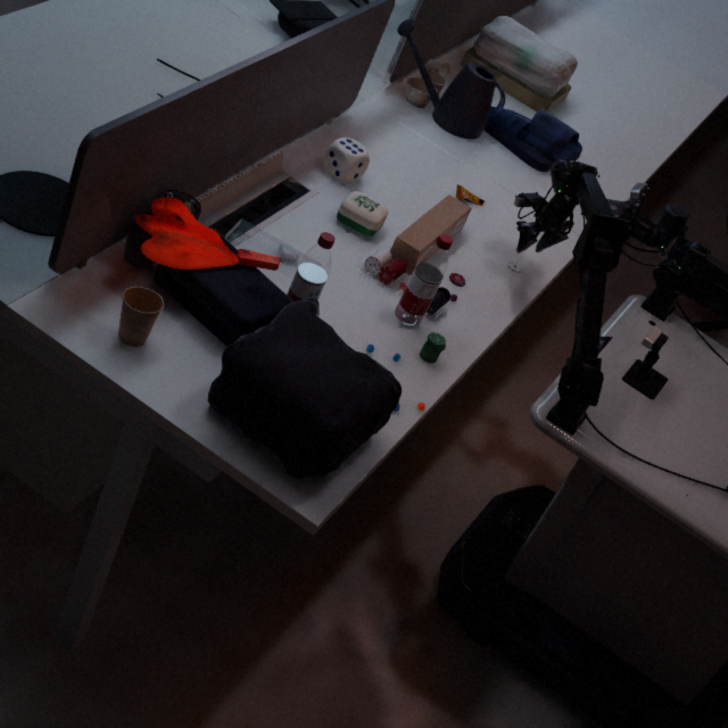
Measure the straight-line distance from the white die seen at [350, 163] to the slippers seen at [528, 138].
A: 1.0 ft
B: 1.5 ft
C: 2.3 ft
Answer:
C
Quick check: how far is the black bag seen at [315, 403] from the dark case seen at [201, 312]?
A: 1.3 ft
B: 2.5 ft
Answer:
A
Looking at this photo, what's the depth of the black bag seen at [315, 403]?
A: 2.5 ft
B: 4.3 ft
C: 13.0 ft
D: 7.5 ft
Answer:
D
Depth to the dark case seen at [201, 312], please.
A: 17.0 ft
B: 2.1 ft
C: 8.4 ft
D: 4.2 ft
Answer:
C
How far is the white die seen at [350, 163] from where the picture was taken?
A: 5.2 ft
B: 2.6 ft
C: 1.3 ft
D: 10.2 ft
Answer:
D
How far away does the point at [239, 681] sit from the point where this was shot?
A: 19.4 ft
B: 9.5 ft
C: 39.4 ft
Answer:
B
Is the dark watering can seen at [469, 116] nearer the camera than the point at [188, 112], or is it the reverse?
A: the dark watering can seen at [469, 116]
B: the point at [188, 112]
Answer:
B
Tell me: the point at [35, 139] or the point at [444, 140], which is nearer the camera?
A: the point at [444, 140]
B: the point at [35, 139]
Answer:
B
